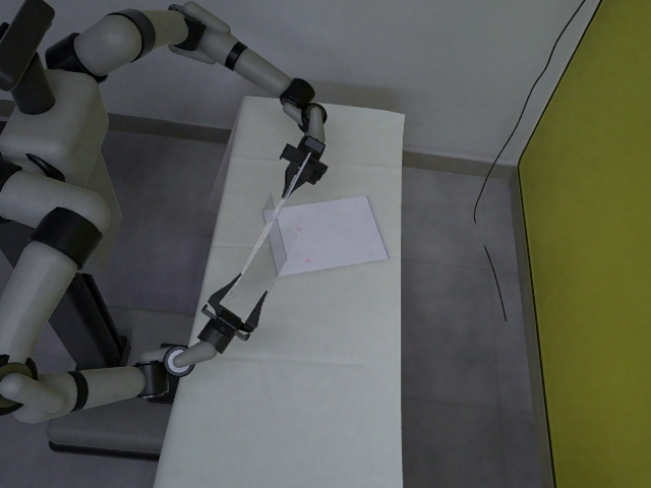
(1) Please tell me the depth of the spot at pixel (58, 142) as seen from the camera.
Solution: 93.9 cm
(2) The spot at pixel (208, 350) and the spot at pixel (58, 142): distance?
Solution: 43.4 cm
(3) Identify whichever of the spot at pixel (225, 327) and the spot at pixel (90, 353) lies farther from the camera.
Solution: the spot at pixel (90, 353)
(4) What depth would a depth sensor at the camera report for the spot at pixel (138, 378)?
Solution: 103.3 cm
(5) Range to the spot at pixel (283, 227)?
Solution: 157.7 cm
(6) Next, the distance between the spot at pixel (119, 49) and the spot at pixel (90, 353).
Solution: 98.1 cm
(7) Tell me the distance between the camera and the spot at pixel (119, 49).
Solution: 103.0 cm
